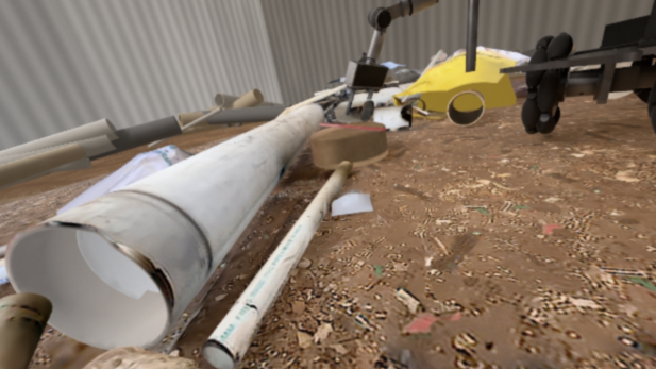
Query: I'm trying to figure out if the surface at (127, 207) or the large white pipe located at (115, 289) is closer to the camera. Which? Return JSON.
Result: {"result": "surface at (127, 207)"}
Query: How far away from the viewer does the short tan pipe located at (465, 118) sit? (Unit: mm) Return JSON.
Result: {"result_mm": 800}
Query: If I'm looking through this camera, how far away is the white paper scrap located at (359, 203)? (Unit: mm) Return JSON.
Result: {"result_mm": 353}
Query: Estimate the true distance between the short tan pipe located at (465, 118) and the thin cream pipe located at (231, 350). (Unit: mm) Return JSON.
Result: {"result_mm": 888}
Query: Which of the surface at (366, 114) and the thin cream pipe located at (231, 350) is at the greater distance from the camera? Return JSON.
Result: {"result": "surface at (366, 114)"}
Query: What depth would a depth sensor at the camera report for the surface at (252, 190)? (Unit: mm) Return JSON.
Result: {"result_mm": 311}
